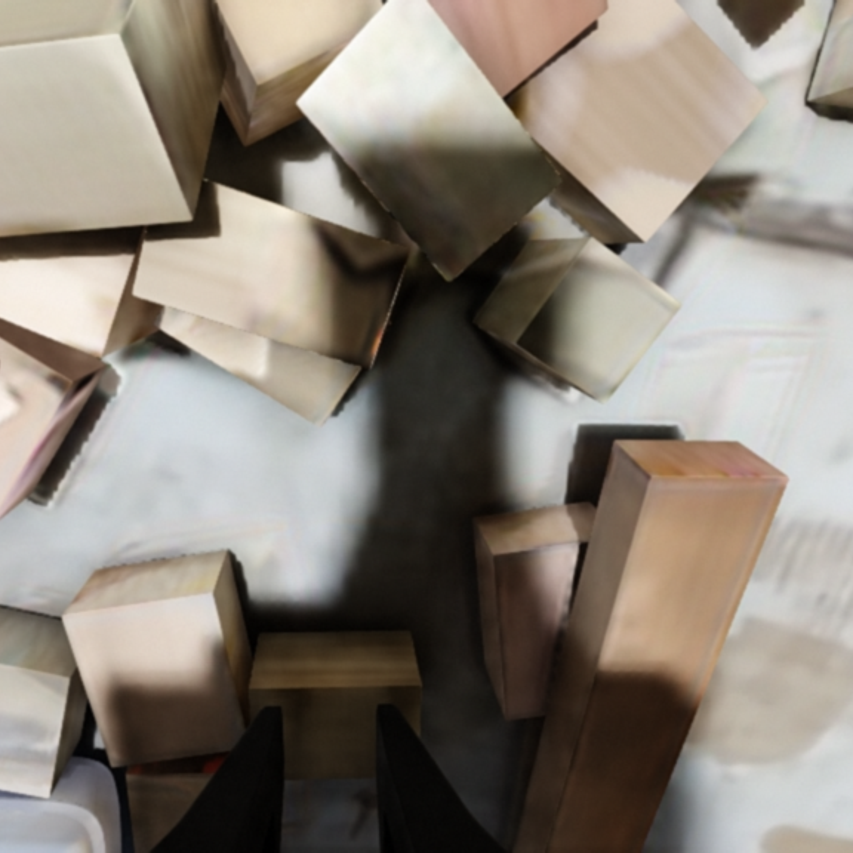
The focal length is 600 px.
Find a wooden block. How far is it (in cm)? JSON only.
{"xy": [122, 621], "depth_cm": 9.8}
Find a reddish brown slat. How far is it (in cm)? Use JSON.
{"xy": [704, 527], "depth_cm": 7.8}
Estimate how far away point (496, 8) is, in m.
0.065
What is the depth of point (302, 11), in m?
0.065
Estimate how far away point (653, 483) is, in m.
0.075
